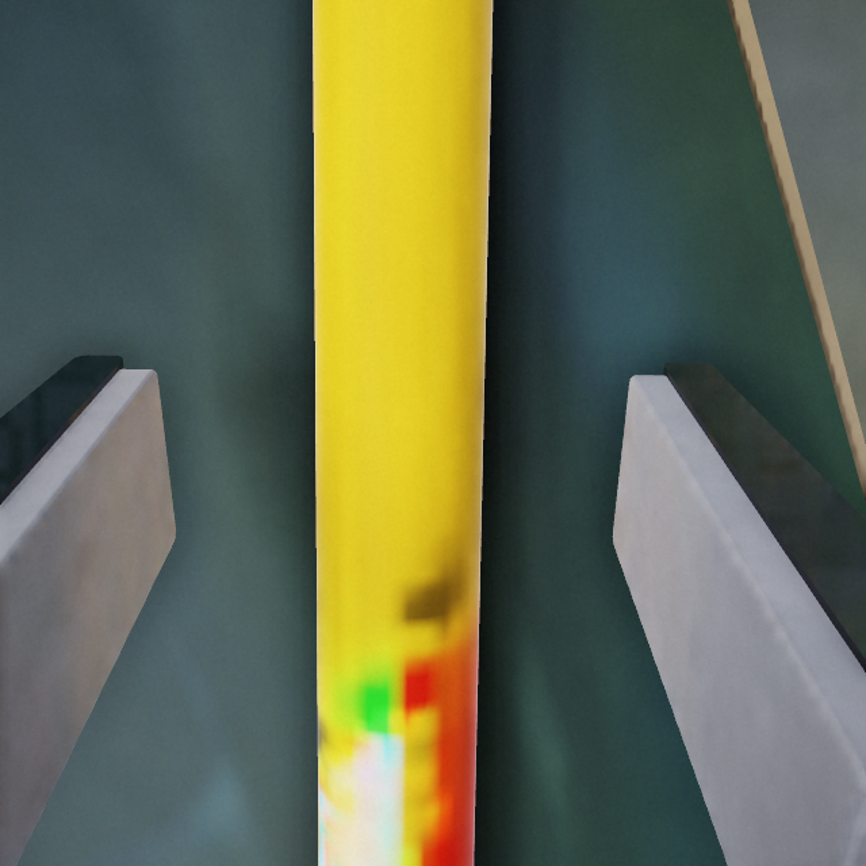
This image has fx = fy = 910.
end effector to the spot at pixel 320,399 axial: 0.7 cm.
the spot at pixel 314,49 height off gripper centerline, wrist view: 3.4 cm up.
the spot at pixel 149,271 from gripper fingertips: 3.7 cm.
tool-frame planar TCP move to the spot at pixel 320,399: 0.7 cm left, 0.3 cm up.
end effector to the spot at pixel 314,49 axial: 1.6 cm.
